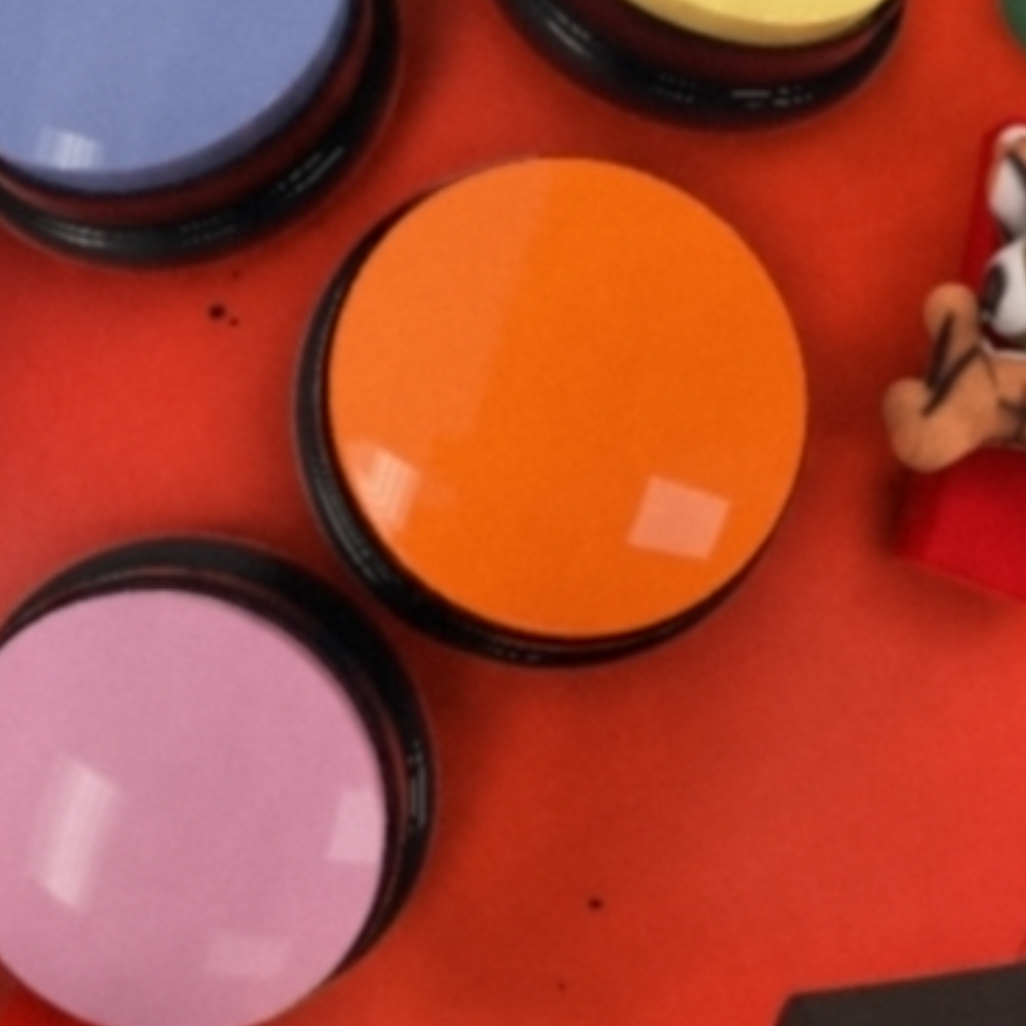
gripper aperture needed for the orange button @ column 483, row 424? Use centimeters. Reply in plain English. Width-wise, the orange button @ column 483, row 424 comes in at 7.5 cm.
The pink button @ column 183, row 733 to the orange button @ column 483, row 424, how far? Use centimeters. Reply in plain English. The segment joining the pink button @ column 183, row 733 and the orange button @ column 483, row 424 has a length of 6.0 cm.
